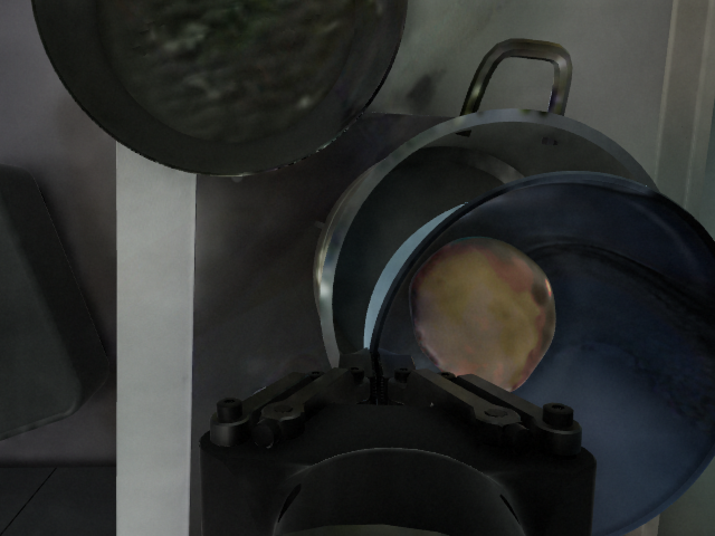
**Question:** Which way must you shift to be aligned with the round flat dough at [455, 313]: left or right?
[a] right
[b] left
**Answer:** a

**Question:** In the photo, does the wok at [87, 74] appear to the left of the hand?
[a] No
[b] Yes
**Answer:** b

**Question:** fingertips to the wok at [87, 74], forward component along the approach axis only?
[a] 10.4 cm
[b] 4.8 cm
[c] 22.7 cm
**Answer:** c

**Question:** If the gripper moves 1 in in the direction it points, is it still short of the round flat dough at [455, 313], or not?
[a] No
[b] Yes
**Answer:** b

